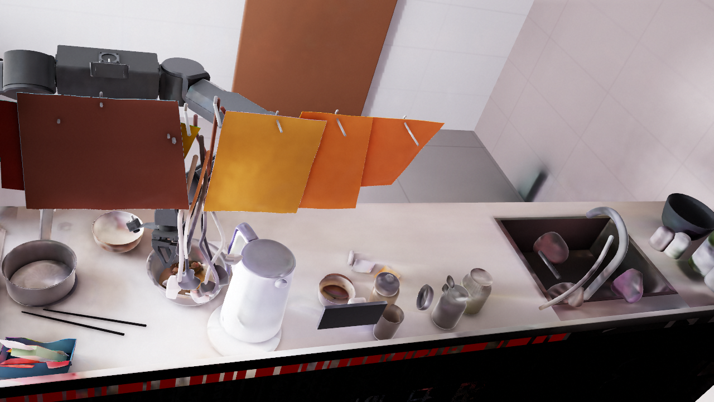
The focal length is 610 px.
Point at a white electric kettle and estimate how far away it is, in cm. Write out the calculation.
Pixel: (261, 313)
Edge pixels: (241, 340), (266, 238)
Size in the image = √((266 − 241)² + (340 − 238)²) = 105 px
Actual size ≈ 26.6 cm
Depth = focal length × actual size ÷ size in the image = 610 × 26.6 ÷ 105 = 154.5 cm
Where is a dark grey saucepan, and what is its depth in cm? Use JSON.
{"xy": [45, 266], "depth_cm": 155.6}
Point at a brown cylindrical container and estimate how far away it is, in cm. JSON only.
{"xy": [386, 290], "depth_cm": 162.2}
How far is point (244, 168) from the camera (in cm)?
110.9
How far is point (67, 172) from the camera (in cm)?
97.3
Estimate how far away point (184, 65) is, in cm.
177.0
